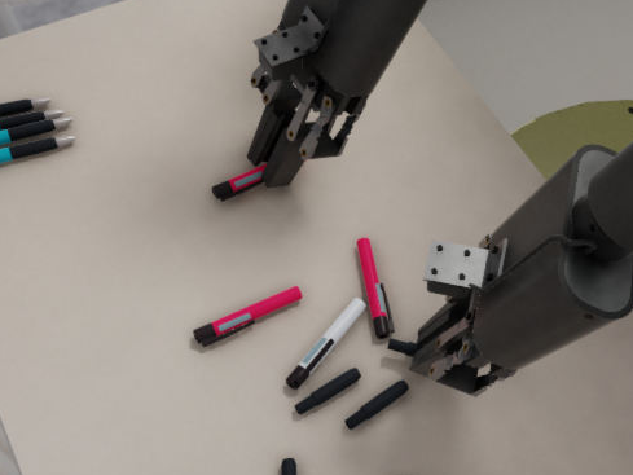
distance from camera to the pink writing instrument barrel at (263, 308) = 0.592 metres
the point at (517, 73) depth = 1.728 metres
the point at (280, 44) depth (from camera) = 0.554 metres
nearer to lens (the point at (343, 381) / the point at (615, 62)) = The point at (343, 381)
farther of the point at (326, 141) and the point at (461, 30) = The point at (461, 30)
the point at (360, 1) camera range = 0.515 metres
